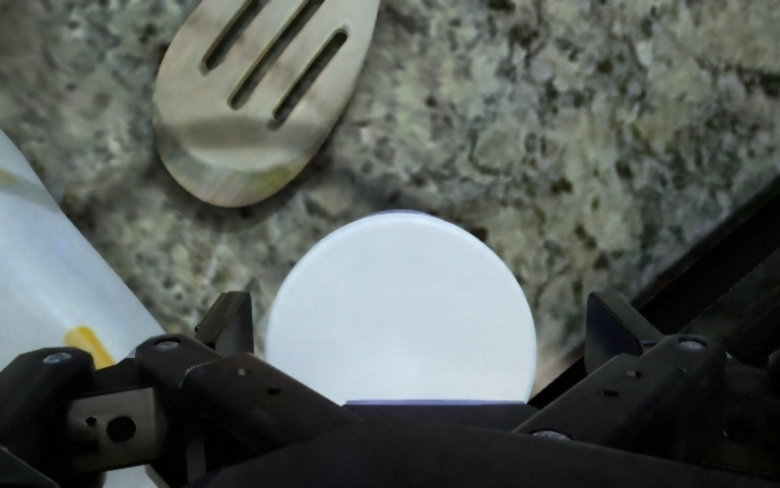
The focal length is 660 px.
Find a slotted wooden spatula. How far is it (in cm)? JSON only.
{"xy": [189, 107], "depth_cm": 22.1}
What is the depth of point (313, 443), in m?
0.053
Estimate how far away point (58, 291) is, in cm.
18.6
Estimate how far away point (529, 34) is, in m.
0.232
